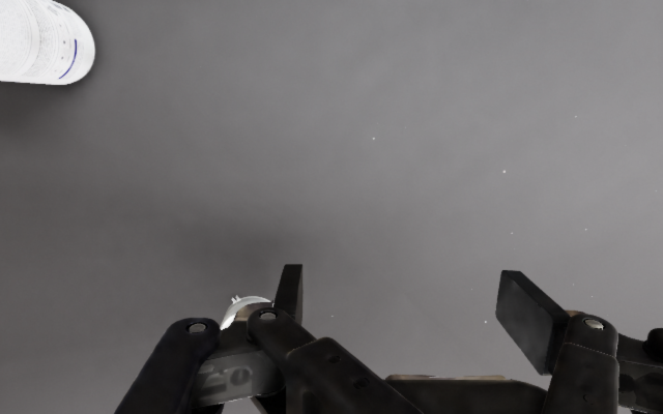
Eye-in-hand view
Point 410,172 lies at roughly 345 mm from the camera.
Point 346,166 and point 310,305 are 139 mm apart.
The depth of point 410,99 is 329 mm.
